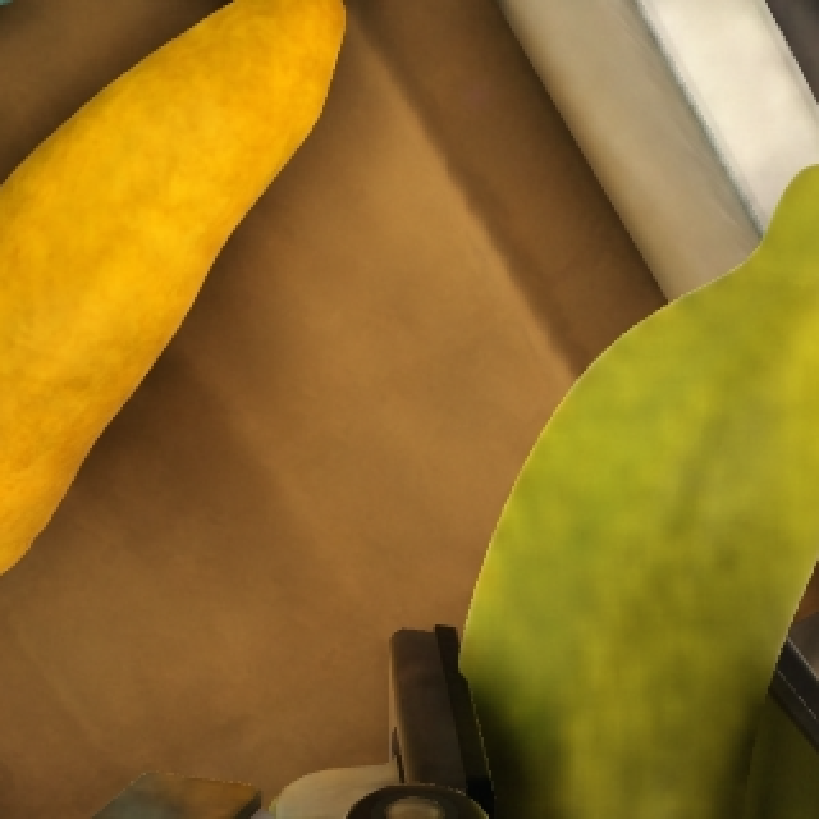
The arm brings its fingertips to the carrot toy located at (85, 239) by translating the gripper 5.8 centimeters left, 4.2 centimeters up and 5.2 centimeters forward.
